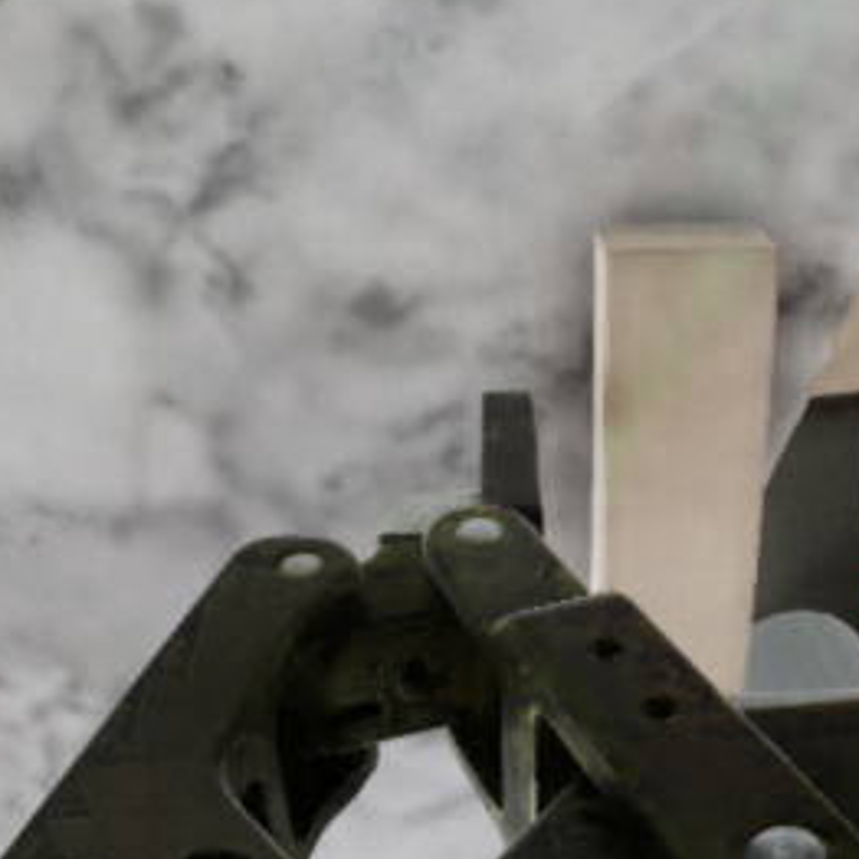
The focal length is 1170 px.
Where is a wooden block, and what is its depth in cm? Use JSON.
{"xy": [686, 539], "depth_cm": 17.4}
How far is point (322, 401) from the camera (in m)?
0.181
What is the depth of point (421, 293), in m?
0.176
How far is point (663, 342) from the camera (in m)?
0.163
